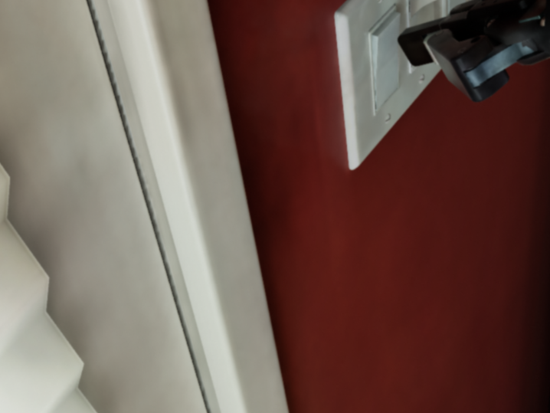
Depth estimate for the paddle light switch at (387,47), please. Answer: around 65.5 cm
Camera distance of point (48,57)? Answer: around 43.0 cm
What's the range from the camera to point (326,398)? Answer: around 79.2 cm
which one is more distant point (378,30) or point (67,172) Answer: point (378,30)
